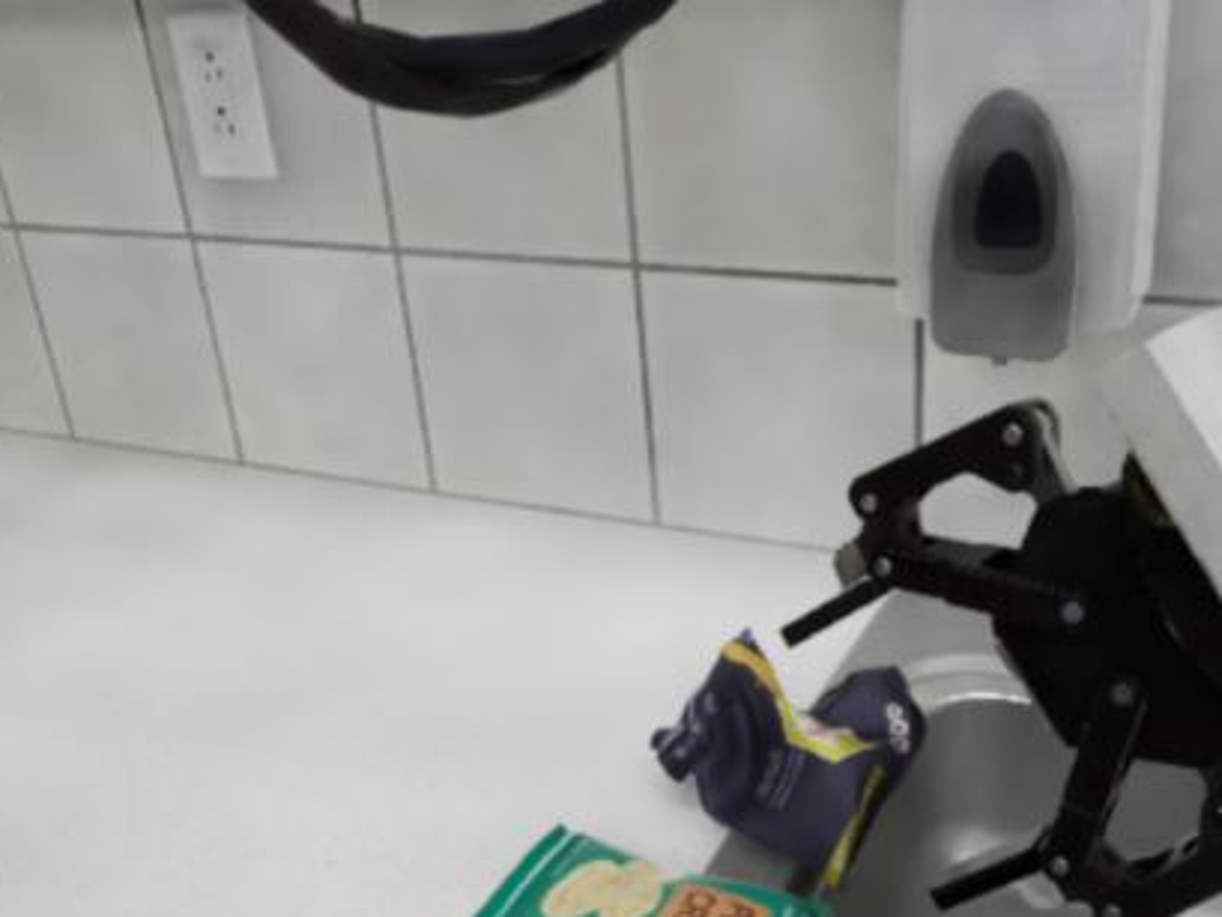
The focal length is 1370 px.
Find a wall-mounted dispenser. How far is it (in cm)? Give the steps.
Location: (1005, 252)
Edges: (1003, 89), (1003, 367)
Apparent size = 367 - 89 = 278 px
Physical size ≈ 14.8 cm
Depth = focal length × physical size / apparent size = 1370 × 14.8 / 278 = 72.9 cm
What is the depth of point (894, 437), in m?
0.924
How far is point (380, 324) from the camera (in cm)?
106.5
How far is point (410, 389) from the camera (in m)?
1.081
